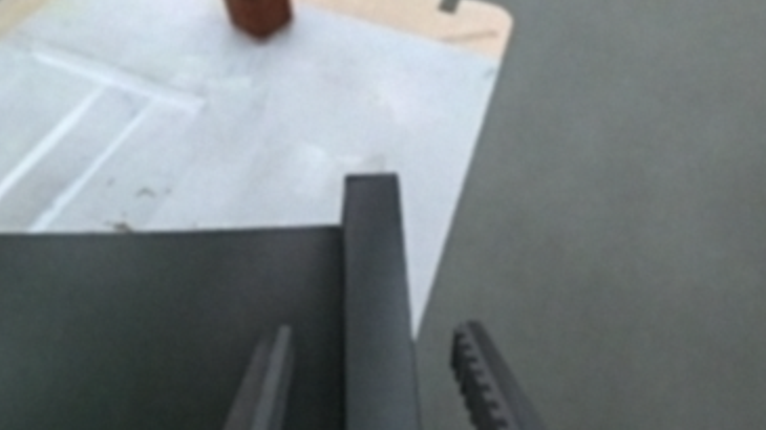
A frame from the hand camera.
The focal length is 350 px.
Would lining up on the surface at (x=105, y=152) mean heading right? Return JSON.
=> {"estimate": false}
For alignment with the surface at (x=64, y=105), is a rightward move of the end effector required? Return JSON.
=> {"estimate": false}
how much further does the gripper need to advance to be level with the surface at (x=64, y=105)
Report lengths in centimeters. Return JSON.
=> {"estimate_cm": 27.9}
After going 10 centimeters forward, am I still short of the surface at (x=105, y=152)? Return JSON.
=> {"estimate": true}
